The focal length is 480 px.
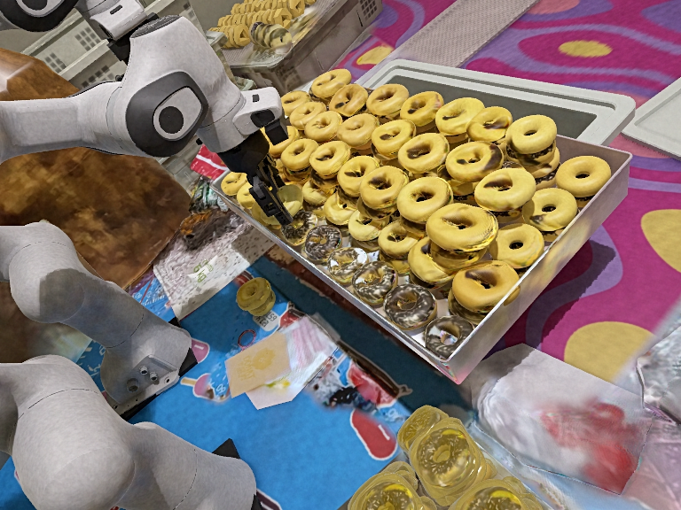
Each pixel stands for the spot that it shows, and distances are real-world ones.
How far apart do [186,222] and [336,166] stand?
69.2cm

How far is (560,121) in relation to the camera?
2.922 feet

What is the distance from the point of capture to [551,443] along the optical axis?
2.135ft

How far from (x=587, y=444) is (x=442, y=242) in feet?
1.090

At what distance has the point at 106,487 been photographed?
502 mm

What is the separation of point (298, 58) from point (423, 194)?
3.444 ft

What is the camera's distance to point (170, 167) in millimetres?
1409

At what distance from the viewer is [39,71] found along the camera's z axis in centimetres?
110.0

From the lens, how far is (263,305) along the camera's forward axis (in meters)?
1.042

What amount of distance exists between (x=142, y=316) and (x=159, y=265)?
1.238 ft

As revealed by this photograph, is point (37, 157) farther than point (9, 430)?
Yes

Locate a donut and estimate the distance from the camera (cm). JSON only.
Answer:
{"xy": [398, 176], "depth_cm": 72.8}

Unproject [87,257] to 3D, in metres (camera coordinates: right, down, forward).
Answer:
(-0.656, 0.006, 1.245)

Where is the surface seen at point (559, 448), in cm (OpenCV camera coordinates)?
(29.3, 26.0, 64.4)

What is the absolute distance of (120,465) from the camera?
20.31 inches

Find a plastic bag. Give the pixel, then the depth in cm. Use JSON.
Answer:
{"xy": [565, 413], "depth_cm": 66.3}

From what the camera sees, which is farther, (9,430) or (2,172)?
(2,172)

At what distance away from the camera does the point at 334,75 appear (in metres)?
1.003

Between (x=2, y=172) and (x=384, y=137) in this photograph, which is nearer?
(x=384, y=137)
